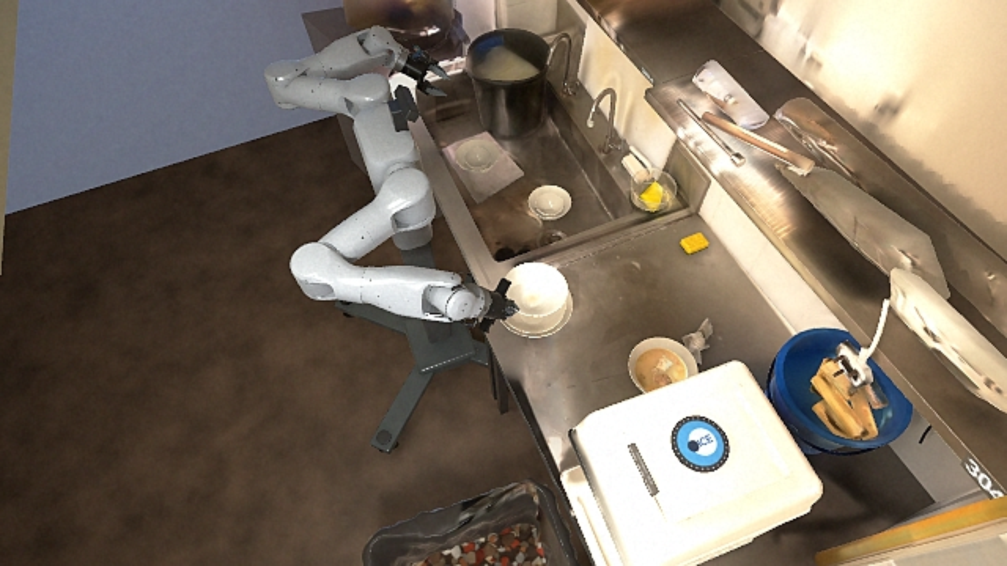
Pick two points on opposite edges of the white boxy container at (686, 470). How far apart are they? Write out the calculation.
True span ≈ 29.8 cm
Opposite edges: (653, 390), (721, 554)
Span in pixels = √((721 - 653)² + (554 - 390)²) = 178 px
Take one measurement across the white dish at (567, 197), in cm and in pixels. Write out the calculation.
True span ≈ 14.8 cm
Opposite edges: (528, 202), (571, 202)
Span in pixels = 571 - 528 = 43 px
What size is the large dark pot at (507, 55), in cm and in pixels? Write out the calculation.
True span ≈ 40.2 cm
Opposite edges: (508, 28), (508, 137)
Span in pixels = 137 - 28 = 109 px
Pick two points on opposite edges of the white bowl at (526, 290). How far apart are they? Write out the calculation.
True span ≈ 15.4 cm
Opposite edges: (536, 262), (536, 317)
Span in pixels = 317 - 262 = 55 px
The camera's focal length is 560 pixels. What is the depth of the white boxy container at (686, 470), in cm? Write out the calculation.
Depth = focal length · true span / span in pixels = 560 · 29.8 / 178 = 93.8 cm
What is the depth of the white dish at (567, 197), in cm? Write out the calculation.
Depth = focal length · true span / span in pixels = 560 · 14.8 / 43 = 192.7 cm
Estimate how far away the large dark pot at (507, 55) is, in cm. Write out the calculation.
Depth = focal length · true span / span in pixels = 560 · 40.2 / 109 = 206.5 cm
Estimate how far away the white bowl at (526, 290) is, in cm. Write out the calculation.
Depth = focal length · true span / span in pixels = 560 · 15.4 / 55 = 156.8 cm
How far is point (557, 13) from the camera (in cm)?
217.8
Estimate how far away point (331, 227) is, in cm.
293.4
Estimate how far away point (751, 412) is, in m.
0.990
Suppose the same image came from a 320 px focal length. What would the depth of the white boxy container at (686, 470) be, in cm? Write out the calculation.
Depth = focal length · true span / span in pixels = 320 · 29.8 / 178 = 53.6 cm
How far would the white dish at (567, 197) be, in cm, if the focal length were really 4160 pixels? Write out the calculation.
Depth = focal length · true span / span in pixels = 4160 · 14.8 / 43 = 1431.8 cm
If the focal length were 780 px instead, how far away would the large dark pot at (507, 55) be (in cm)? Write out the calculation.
Depth = focal length · true span / span in pixels = 780 · 40.2 / 109 = 287.7 cm
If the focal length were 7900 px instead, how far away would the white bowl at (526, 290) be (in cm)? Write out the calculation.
Depth = focal length · true span / span in pixels = 7900 · 15.4 / 55 = 2212.0 cm
